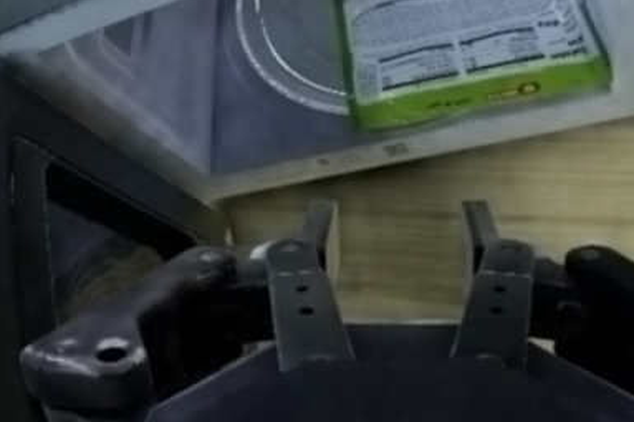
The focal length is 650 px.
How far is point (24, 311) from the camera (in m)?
0.225
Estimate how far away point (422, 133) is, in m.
0.410
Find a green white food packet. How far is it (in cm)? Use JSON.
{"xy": [487, 32], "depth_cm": 37.9}
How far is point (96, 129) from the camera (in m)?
0.359
